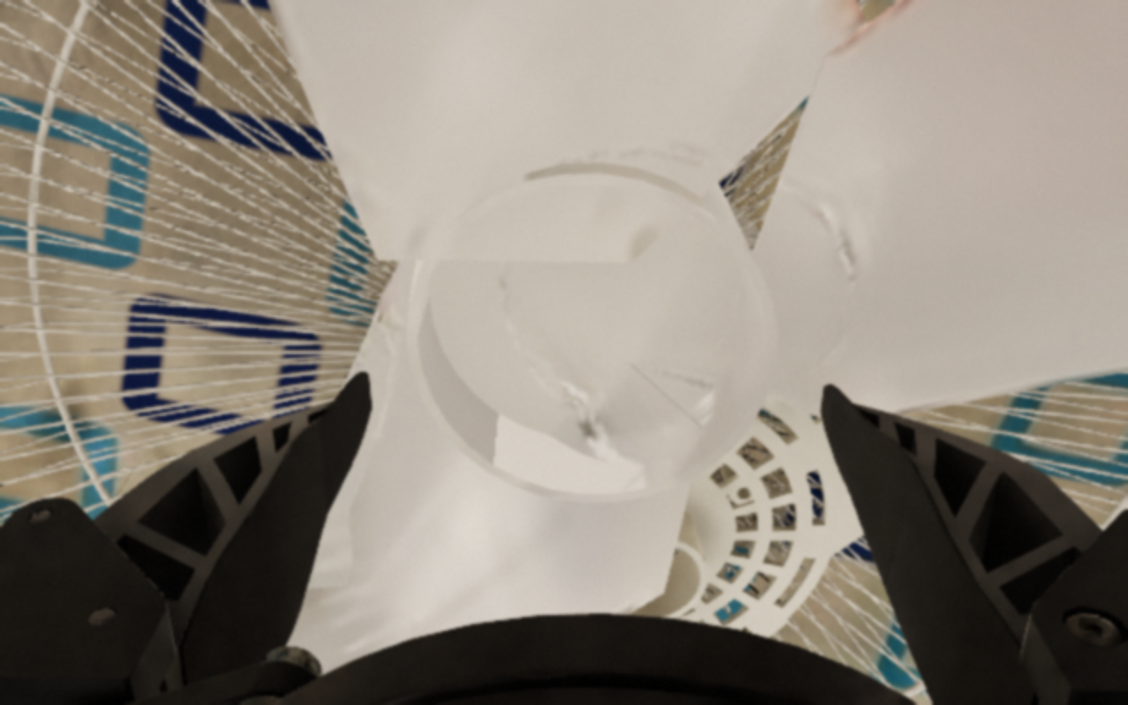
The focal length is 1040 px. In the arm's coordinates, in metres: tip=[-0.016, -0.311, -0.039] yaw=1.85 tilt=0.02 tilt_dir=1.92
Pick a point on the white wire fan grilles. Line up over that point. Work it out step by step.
White wire fan grilles: pixel (39, 152)
Where the gripper would land: (588, 327)
Gap right in the picture ≈ -0.140 m
Gap up in the picture ≈ 0.016 m
Picture right, in the arm's axes = (cos(yaw), sin(yaw)) = (cos(1.85), sin(1.85)) = (-0.276, 0.961)
Picture up, in the arm's axes = (-sin(yaw), cos(yaw)) = (-0.961, -0.276)
Move = gap right * picture right + gap up * picture up = -0.140 * (-0.276, 0.961) + 0.016 * (-0.961, -0.276) = (0.023, -0.139) m
Target = tip + move = (-0.016, -0.311) + (0.023, -0.139) = (0.007, -0.450) m
Distance to move = sqrt(0.023^2 + (-0.139)^2) = 0.141 m
Lined up before the move (within 0.02 m)? 0.141 >= 0.02, so no
